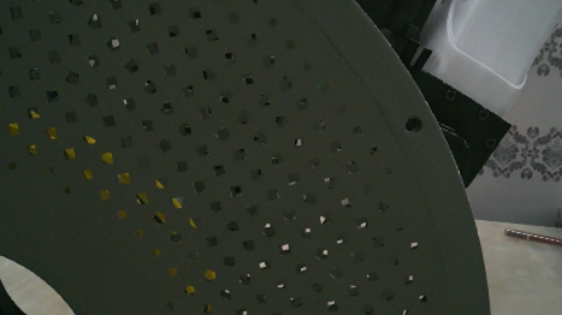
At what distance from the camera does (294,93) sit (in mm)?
93

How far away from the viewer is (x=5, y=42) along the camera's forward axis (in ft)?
0.299

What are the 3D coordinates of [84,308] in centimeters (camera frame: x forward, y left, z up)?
(9.9, 3.6, -2.7)

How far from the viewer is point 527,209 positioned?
0.723 metres

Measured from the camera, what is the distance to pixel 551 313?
0.484m

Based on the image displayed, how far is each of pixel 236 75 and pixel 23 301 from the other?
477 millimetres

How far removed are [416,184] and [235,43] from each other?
0.039m

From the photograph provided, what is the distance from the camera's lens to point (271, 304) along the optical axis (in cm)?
9.9

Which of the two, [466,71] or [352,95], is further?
[466,71]

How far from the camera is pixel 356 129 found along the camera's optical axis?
15.9cm

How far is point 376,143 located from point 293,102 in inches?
0.62

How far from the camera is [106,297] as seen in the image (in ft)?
0.325

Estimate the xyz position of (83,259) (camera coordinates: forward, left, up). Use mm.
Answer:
(98, 35, -18)

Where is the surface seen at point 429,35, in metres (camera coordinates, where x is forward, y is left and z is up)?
(0.294, -0.079, 0.065)

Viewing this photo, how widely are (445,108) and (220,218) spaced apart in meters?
0.211

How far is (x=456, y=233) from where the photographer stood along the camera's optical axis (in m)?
0.097

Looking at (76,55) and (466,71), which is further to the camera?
(466,71)

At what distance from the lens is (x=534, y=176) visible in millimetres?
708

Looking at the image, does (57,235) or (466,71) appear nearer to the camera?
(57,235)
